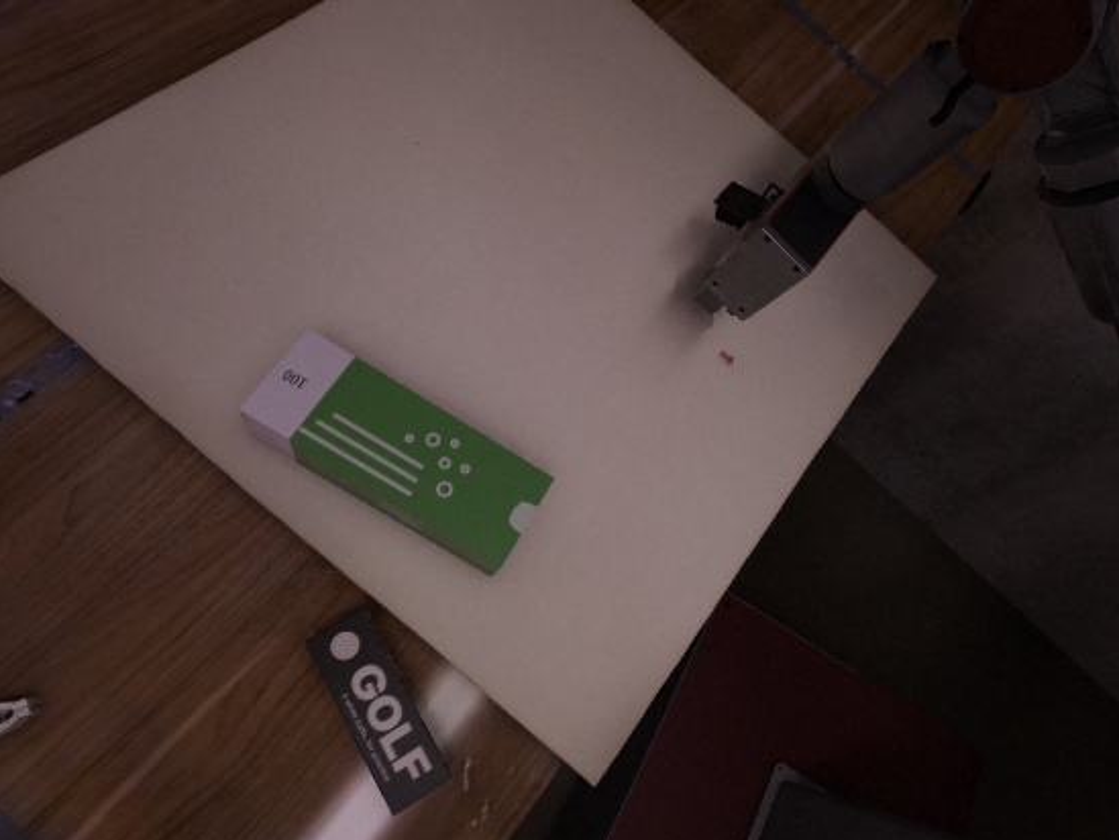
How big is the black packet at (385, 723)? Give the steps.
True size: about 12.6 cm
Opposite edges: (334, 624), (423, 797)
Apparent size = sqrt((423 - 334)^2 + (797 - 624)^2) = 195 px
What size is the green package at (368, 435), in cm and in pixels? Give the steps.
True size: about 20.2 cm
Opposite edges: (269, 375), (523, 528)
Apparent size = sqrt((523 - 269)^2 + (528 - 375)^2) = 297 px
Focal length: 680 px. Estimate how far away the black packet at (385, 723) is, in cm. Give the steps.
Depth = focal length * true size / apparent size = 680 * 12.6 / 195 = 43.9 cm
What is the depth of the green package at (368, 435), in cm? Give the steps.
Depth = focal length * true size / apparent size = 680 * 20.2 / 297 = 46.2 cm
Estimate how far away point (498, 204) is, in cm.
61.2
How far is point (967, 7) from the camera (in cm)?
33.1
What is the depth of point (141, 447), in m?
0.489
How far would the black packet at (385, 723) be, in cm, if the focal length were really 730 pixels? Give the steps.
Depth = focal length * true size / apparent size = 730 * 12.6 / 195 = 47.2 cm
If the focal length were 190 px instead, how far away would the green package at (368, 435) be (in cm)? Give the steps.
Depth = focal length * true size / apparent size = 190 * 20.2 / 297 = 12.9 cm
